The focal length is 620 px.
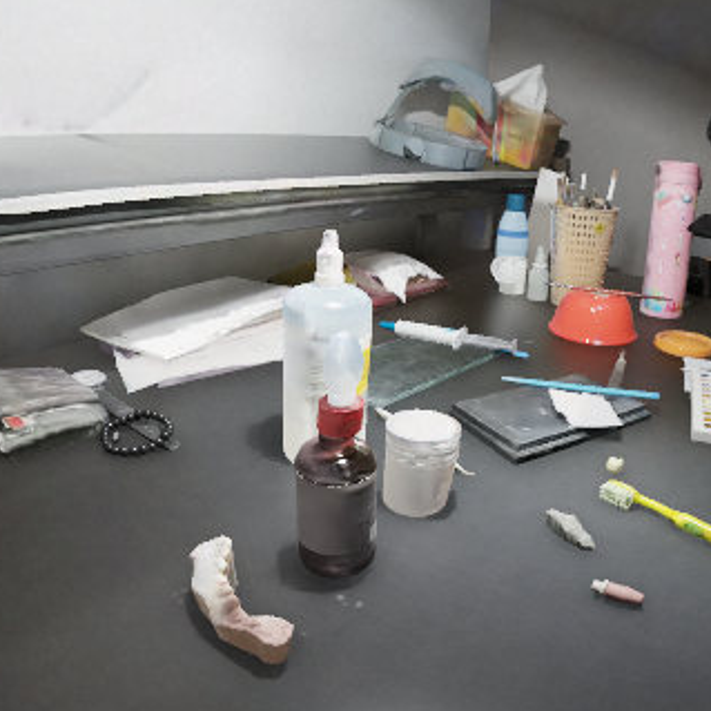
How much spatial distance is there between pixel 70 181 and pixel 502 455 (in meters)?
0.377

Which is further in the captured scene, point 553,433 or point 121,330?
point 121,330

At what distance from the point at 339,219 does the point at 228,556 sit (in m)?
0.413

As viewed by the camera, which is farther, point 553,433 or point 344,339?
point 553,433

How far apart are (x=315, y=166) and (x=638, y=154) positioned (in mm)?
781

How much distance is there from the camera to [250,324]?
0.654 meters

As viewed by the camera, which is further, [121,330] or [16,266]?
[121,330]

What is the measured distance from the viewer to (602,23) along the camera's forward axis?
1.038 metres

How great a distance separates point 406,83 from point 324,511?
779 millimetres

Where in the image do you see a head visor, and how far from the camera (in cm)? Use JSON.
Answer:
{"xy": [466, 159], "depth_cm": 79.4}

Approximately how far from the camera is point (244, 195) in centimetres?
50.7

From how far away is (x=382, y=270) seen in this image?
828mm

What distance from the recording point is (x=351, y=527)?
307 mm

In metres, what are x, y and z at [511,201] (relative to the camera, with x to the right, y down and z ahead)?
(0.240, -0.234, 0.904)

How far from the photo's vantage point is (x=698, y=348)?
25.62 inches

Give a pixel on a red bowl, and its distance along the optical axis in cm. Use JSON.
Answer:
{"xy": [573, 319], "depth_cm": 69.9}

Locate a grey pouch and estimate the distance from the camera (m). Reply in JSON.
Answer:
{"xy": [41, 417], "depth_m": 0.427}

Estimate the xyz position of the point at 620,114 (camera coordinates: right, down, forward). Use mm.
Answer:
(528, -470, 1078)

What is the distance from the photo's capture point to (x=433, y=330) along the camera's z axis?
2.183 feet

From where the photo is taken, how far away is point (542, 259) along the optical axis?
0.854 meters

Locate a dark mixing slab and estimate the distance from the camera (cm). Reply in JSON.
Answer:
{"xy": [540, 424], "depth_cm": 46.6}
